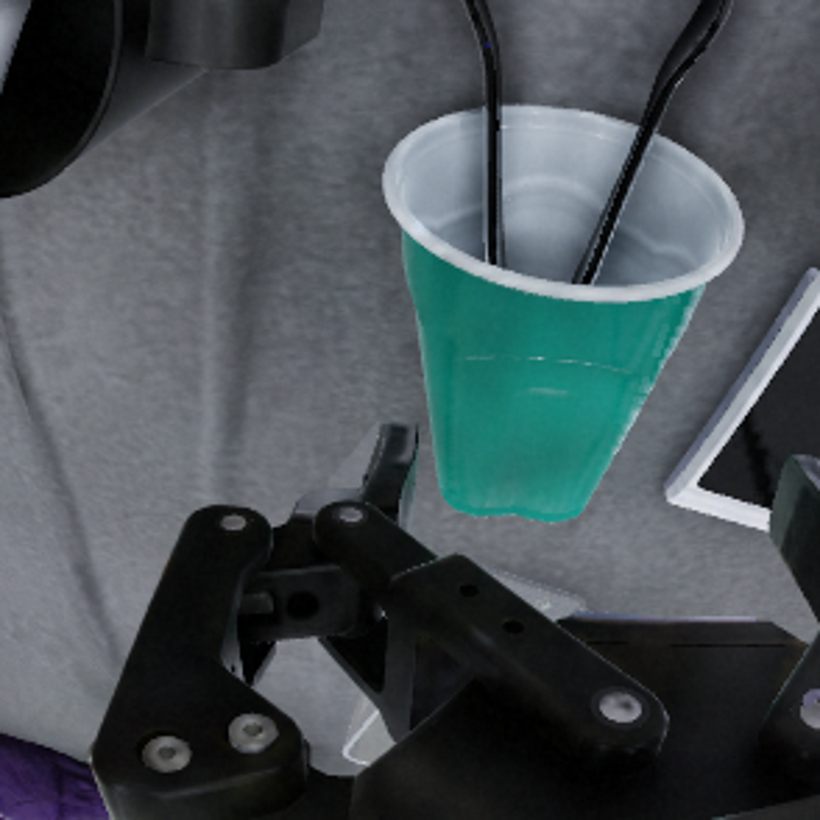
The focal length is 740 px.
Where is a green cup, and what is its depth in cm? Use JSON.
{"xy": [556, 372], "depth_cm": 18.7}
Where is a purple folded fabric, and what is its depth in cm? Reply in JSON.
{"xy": [43, 796], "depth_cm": 50.9}
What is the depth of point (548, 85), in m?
0.224
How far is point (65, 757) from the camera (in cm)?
54.6
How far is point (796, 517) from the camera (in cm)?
15.1
